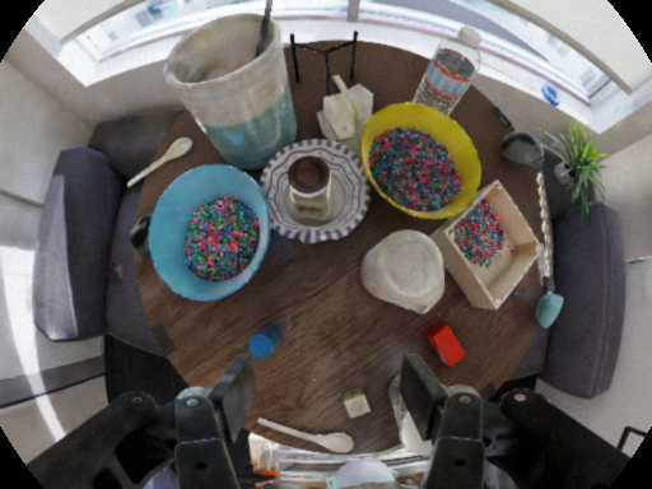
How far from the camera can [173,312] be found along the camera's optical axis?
13.36 inches

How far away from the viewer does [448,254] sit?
316mm

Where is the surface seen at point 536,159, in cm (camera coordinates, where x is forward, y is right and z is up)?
(31.1, 35.2, 14.2)

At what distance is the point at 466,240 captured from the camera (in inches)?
13.70

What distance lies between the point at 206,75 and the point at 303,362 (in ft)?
1.366

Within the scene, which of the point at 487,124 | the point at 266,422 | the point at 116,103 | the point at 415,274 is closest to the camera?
the point at 415,274

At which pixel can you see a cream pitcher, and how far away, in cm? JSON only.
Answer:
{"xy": [392, 268], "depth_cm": 24.9}

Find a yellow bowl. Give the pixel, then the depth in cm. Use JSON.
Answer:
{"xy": [436, 175], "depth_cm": 34.1}

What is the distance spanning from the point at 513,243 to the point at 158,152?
641 mm

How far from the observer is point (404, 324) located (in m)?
0.339

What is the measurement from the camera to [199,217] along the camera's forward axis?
13.62 inches

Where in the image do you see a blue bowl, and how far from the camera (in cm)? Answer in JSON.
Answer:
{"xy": [199, 210], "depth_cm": 34.5}

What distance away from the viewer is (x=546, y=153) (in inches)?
34.84

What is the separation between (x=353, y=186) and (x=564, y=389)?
56.71 inches

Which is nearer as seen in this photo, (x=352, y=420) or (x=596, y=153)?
(x=352, y=420)

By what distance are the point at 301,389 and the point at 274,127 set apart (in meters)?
0.353

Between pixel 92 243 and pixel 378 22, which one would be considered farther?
pixel 92 243

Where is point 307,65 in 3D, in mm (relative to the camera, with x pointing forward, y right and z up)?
(407, -35, 340)

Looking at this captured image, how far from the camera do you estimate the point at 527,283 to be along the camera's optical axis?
1.137 feet

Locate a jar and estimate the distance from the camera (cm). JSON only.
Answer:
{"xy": [312, 208], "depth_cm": 30.1}

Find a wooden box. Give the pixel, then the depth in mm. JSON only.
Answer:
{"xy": [496, 261], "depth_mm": 346}

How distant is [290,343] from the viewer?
0.335 meters

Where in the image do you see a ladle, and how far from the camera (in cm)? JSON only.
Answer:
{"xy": [527, 149], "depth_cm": 31.4}
